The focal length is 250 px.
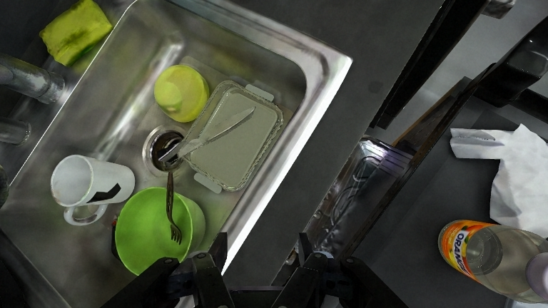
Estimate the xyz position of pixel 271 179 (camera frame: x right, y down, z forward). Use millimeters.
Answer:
(-3, 33, 327)

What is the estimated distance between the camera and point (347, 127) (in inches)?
12.64

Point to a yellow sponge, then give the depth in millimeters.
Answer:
[61, 41], 423 millimeters

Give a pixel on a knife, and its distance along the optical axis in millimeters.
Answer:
[218,132], 478 millimeters

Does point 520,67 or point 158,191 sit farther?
point 158,191

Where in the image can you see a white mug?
(75, 170)

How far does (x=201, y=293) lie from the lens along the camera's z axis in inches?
4.60

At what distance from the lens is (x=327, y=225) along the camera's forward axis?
21.49 inches

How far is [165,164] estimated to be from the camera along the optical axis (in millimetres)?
562

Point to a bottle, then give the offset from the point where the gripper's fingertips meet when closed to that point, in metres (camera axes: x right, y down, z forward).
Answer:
(512,254), offset (0.196, 0.007, -0.009)

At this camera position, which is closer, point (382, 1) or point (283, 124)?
point (382, 1)

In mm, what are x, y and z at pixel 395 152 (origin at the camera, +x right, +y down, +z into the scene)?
(263, -2, 543)

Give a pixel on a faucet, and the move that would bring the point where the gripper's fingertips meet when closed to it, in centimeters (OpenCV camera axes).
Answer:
(28, 76), offset (-37.5, -19.3, 18.6)

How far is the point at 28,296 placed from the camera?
0.378 meters

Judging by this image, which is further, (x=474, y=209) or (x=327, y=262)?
(x=474, y=209)

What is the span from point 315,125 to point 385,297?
237 mm

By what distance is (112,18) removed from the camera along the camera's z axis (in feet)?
1.457

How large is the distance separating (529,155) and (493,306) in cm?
17.5

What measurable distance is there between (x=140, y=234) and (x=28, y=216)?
21.3 centimetres

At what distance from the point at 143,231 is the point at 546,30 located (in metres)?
0.618

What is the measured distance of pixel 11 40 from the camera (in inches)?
18.08

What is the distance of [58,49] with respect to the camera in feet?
1.382
